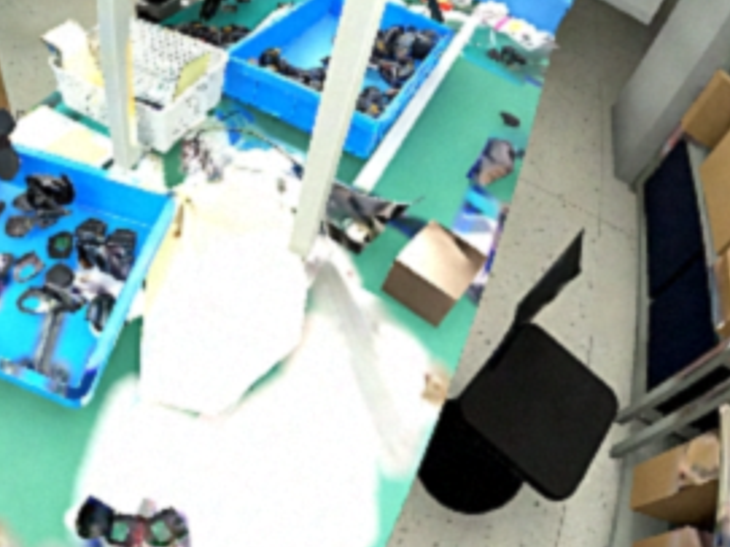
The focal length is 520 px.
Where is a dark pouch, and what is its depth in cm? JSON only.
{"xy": [343, 211], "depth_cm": 92.3}
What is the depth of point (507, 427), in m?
1.113
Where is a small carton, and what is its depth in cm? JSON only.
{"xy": [440, 278], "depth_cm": 85.0}
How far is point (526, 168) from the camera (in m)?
2.508
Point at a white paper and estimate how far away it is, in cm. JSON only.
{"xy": [216, 286], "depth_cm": 84.2}
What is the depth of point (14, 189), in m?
0.864
